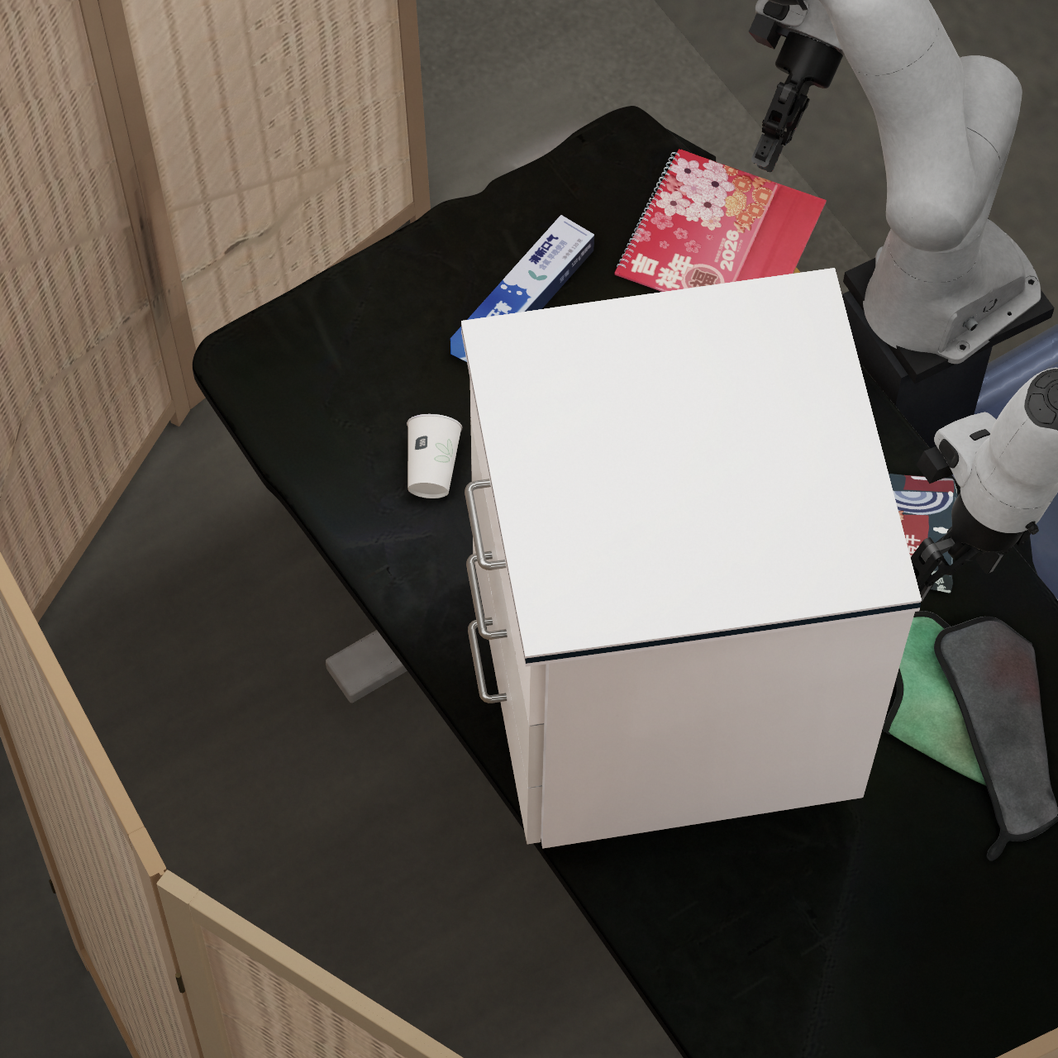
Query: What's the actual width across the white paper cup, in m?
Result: about 0.06 metres
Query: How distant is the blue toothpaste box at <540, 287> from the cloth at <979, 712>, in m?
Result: about 0.77 metres
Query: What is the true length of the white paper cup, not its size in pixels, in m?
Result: about 0.10 metres
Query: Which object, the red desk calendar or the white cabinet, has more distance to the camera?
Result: the red desk calendar
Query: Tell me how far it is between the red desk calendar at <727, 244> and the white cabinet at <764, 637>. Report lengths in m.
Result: about 0.95 metres
